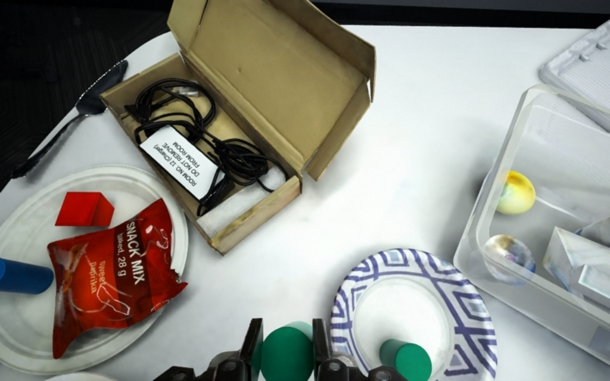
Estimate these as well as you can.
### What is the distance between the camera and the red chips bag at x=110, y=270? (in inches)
about 10.9 inches

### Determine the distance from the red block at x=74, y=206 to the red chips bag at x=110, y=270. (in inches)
about 4.0 inches

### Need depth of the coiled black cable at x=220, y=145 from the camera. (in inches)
about 13.9 inches

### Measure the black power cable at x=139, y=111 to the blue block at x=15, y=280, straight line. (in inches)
about 9.0 inches

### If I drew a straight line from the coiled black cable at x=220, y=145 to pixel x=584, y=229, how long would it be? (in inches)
about 16.8 inches

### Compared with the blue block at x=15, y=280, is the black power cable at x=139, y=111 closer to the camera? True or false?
false

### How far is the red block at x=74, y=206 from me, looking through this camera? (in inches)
about 12.7 inches

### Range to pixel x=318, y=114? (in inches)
about 12.2 inches

